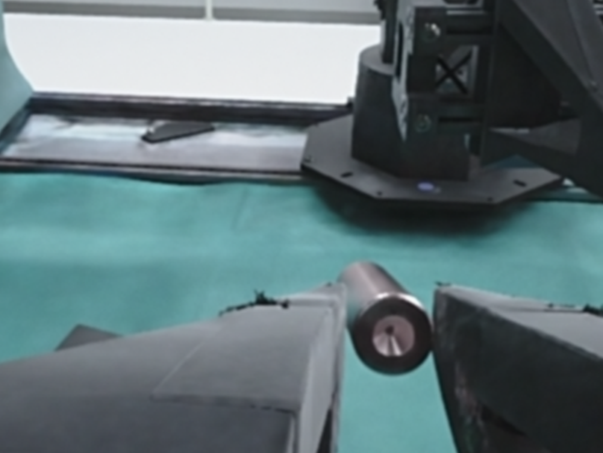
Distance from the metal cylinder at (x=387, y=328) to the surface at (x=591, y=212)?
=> approx. 54.0 centimetres
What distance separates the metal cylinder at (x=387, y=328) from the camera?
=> approx. 12.4 centimetres
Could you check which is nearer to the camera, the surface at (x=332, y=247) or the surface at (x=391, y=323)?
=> the surface at (x=391, y=323)
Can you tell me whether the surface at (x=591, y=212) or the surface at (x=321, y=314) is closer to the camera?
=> the surface at (x=321, y=314)
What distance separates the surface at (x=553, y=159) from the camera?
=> approx. 23.3 centimetres
